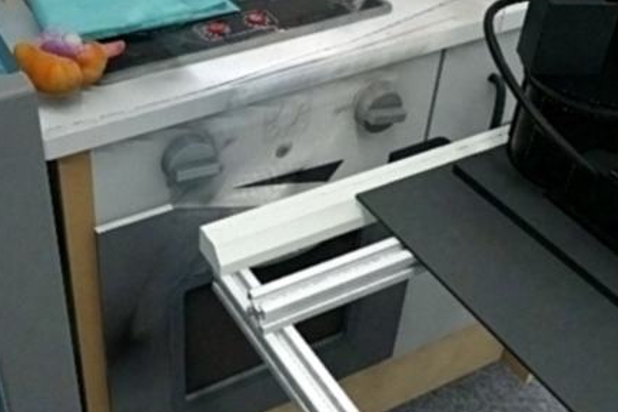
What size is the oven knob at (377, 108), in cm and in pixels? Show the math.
Physical span ≈ 4.2 cm
Edge pixels: (354, 119), (400, 98)
Span in the image = √((400 - 354)² + (119 - 98)²) = 51 px
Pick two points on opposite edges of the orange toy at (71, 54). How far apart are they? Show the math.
Physical span ≈ 4.5 cm
Edge pixels: (56, 27), (87, 84)
Span in the image = √((87 - 56)² + (84 - 27)²) = 65 px
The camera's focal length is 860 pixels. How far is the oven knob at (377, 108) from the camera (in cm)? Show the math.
Depth = focal length · physical span / span in the image = 860 · 4.2 / 51 = 70.8 cm
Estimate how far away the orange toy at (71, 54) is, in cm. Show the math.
Depth = focal length · physical span / span in the image = 860 · 4.5 / 65 = 59.5 cm
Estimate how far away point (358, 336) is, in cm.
93.1
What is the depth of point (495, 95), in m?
0.811
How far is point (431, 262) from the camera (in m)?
0.513
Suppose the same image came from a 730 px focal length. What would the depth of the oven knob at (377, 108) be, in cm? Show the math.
Depth = focal length · physical span / span in the image = 730 · 4.2 / 51 = 60.1 cm
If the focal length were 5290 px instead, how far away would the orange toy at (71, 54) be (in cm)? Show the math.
Depth = focal length · physical span / span in the image = 5290 · 4.5 / 65 = 366.2 cm
